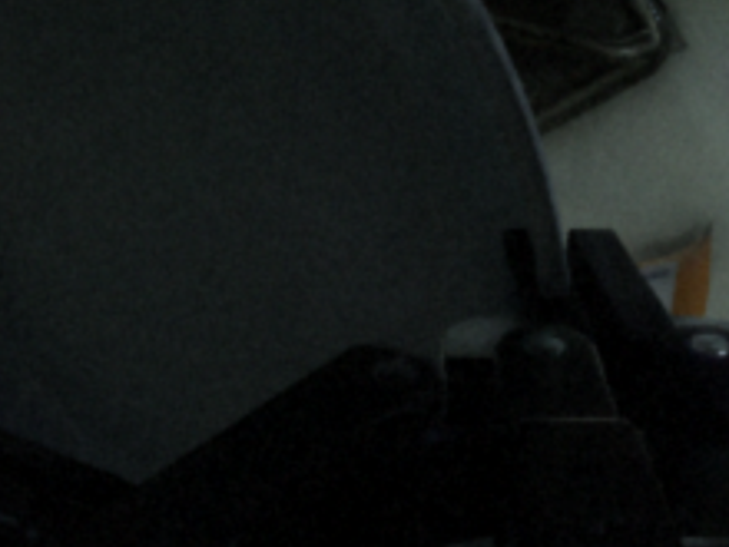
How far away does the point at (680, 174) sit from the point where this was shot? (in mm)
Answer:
395
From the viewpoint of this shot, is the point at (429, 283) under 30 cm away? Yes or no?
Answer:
yes
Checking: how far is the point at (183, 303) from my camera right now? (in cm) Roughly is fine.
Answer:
23
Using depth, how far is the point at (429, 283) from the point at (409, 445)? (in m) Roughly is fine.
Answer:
0.08
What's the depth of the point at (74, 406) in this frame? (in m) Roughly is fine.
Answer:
0.26
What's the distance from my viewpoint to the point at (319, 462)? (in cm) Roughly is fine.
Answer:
10
